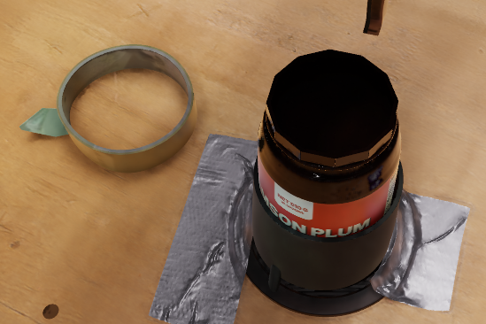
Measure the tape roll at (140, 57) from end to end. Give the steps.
Real size ≈ 8.6 cm
Edges: (64, 77), (191, 135)
Apparent size = sqrt((191 - 64)^2 + (135 - 77)^2) = 140 px
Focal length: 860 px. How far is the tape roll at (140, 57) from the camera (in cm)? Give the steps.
Depth = focal length * real size / apparent size = 860 * 8.6 / 140 = 52.8 cm
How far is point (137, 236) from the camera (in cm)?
51.0
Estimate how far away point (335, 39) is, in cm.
58.5
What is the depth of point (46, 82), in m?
0.568
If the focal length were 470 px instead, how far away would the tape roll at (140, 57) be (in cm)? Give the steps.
Depth = focal length * real size / apparent size = 470 * 8.6 / 140 = 28.9 cm
